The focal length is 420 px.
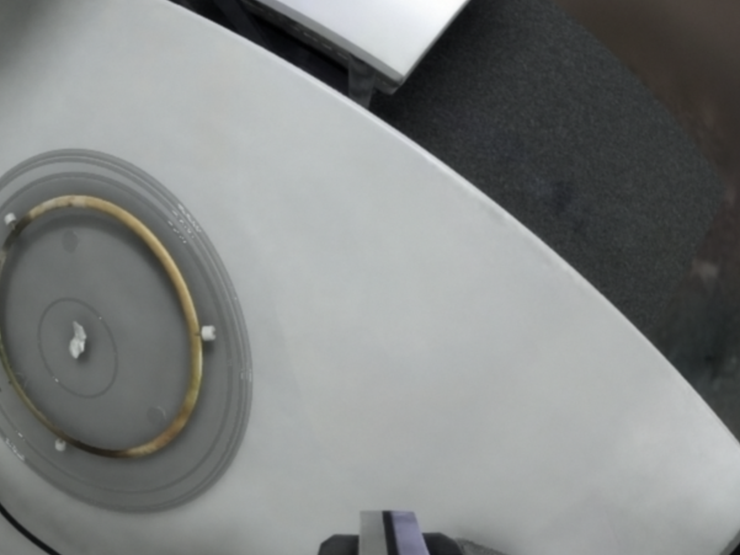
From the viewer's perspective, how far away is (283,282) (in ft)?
0.75

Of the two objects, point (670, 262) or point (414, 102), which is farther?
point (670, 262)

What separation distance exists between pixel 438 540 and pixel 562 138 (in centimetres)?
126.1

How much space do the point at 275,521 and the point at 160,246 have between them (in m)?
0.20

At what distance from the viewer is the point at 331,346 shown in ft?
0.78

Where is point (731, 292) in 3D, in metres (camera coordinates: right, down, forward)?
(1.430, 0.034, 1.211)

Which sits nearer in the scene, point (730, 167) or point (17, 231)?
point (17, 231)

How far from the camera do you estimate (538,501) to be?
26.5 centimetres

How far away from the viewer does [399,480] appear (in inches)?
10.03

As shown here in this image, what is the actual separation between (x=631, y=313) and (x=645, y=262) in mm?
175

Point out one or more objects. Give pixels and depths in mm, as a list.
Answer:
- glass turntable plate (206, 283): 215 mm
- turntable roller ring (30, 217): 199 mm
- black cable (33, 540): 227 mm

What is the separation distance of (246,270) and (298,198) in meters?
0.05

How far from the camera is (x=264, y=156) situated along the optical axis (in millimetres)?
217

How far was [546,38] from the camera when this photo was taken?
3.426ft

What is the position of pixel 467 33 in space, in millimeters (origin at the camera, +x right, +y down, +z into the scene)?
(279, -702, 1038)

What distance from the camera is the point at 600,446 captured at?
0.26 m

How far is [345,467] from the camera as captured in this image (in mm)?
251

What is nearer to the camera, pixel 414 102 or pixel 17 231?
pixel 17 231
